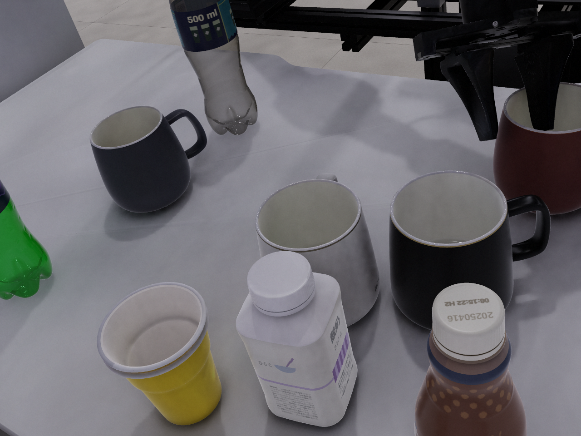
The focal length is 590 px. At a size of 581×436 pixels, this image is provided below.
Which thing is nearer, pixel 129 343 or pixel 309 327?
pixel 309 327

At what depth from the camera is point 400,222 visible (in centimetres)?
46.5

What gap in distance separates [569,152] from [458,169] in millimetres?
134

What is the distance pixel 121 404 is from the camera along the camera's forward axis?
0.459m

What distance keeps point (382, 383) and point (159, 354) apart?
16.7 centimetres

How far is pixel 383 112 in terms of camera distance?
27.44 inches

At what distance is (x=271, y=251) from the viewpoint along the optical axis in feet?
1.419

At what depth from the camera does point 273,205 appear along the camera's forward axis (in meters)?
0.478

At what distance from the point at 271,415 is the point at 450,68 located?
1.019 feet

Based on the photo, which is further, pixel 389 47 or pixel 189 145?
pixel 389 47

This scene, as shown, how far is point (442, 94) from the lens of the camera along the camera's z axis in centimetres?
70.2

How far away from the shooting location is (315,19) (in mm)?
970

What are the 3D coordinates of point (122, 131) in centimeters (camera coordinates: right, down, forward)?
(-18.6, -9.6, 65.6)

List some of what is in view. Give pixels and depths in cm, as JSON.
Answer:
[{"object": "soda bottle", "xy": [217, 77], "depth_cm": 66.6}, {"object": "dark blue mug", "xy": [159, 170], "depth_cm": 60.6}, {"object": "yellow cup", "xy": [151, 341], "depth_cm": 43.8}, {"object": "black cup", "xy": [454, 216], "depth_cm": 48.1}, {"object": "white bottle", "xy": [297, 350], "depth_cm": 35.1}]

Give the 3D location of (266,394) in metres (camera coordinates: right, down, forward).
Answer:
(-0.017, 0.121, 0.408)

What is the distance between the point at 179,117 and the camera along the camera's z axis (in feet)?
2.104

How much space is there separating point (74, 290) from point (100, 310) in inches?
1.83

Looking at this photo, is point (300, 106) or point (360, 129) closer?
point (360, 129)
